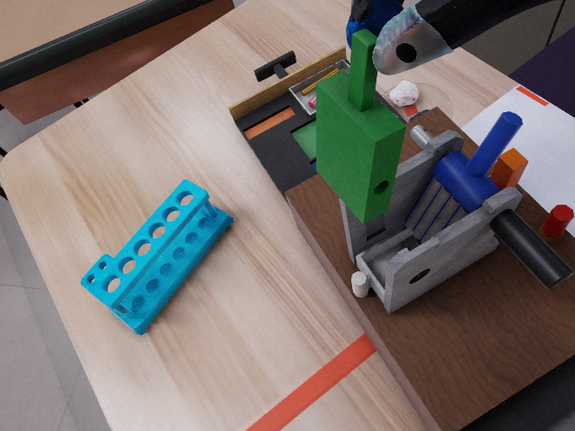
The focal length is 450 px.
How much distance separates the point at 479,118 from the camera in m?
0.534

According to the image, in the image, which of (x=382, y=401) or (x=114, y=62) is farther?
(x=114, y=62)

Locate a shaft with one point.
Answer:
[509,224]

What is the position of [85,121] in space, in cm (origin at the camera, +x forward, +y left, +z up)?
(66.4, 29.5, 13.7)

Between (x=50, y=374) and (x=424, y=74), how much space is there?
1276mm

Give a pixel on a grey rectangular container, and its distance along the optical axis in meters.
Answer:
(303, 102), 0.586 meters

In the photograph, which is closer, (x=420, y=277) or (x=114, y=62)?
(x=420, y=277)

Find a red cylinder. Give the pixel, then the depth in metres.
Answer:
[562,212], 0.344 metres

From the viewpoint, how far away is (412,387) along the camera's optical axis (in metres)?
0.339

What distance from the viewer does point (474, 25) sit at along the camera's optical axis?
0.588 ft

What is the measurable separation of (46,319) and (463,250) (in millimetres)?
1396

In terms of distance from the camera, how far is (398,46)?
0.179 meters

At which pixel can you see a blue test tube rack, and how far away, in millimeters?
[158, 278], 497 millimeters

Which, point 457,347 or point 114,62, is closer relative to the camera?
point 457,347

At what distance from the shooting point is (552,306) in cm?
34.6

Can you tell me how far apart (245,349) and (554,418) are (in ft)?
0.893

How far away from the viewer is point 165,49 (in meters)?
0.863

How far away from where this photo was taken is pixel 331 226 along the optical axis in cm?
41.6

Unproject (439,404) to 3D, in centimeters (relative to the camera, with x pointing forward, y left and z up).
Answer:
(32.9, -11.2, -13.9)

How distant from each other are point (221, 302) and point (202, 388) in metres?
0.088

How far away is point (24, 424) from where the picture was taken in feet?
4.050
